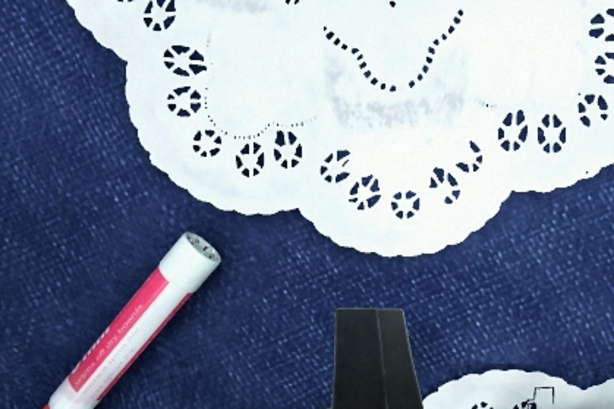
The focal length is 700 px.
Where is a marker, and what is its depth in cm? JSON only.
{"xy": [113, 354], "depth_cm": 27.7}
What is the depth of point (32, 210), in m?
0.289
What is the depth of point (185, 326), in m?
0.296
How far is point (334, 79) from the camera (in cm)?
27.2
